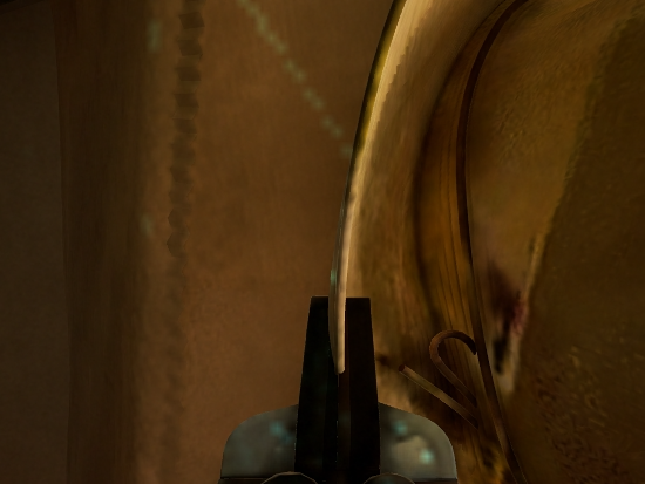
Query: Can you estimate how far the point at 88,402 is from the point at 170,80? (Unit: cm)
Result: Estimated: 14.5 cm.
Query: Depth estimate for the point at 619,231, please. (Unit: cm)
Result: Around 10.5 cm.
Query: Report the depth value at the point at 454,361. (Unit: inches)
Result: Estimated at 6.0 in.
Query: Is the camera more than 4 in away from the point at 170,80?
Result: Yes
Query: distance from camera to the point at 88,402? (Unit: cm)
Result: Looks like 22.6 cm.
